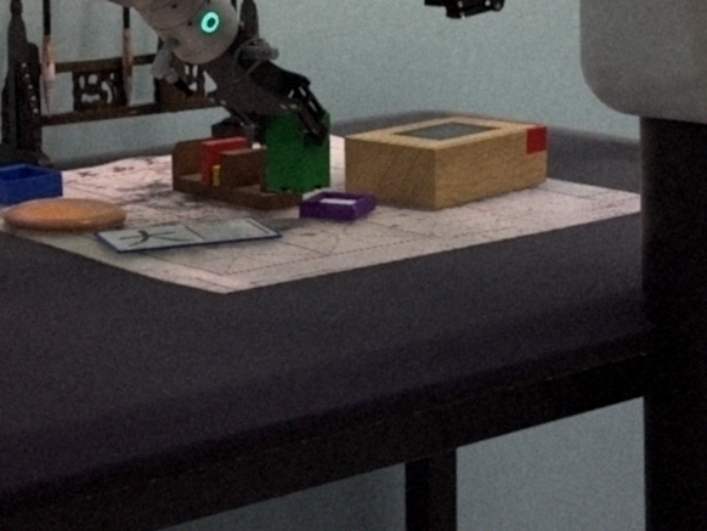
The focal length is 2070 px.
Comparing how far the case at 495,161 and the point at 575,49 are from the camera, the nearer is the case at 495,161.
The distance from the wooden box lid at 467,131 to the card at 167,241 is 1 foot.
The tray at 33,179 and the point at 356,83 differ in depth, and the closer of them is the tray at 33,179.
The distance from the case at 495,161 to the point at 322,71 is 2 feet.
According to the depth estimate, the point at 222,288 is 5 feet from the camera.
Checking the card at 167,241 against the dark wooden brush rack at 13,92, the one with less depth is the card.
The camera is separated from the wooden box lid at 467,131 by 6 feet.
